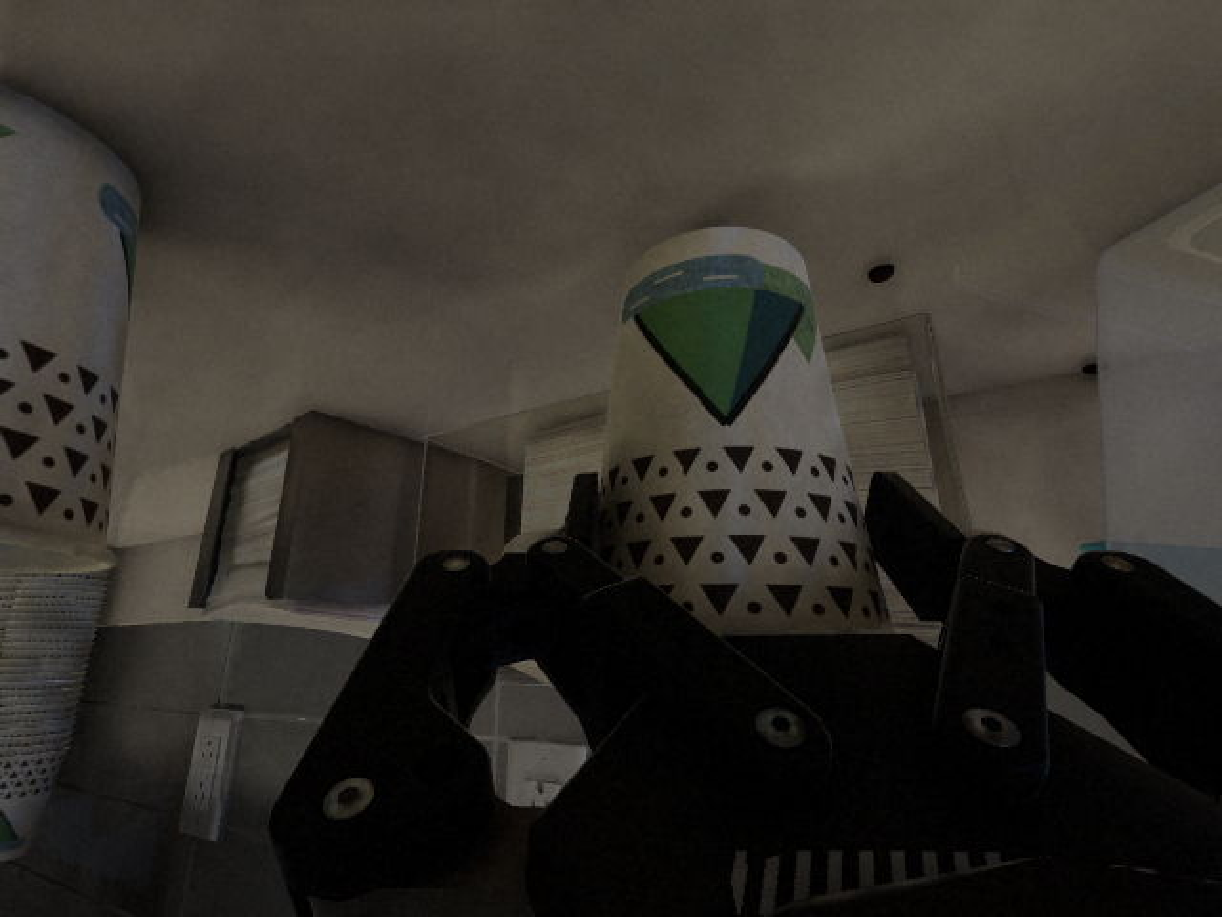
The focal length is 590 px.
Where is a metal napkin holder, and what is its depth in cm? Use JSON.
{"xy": [346, 539], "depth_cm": 35.4}
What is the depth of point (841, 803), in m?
0.068
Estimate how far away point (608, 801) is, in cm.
6.8
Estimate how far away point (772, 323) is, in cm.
15.4
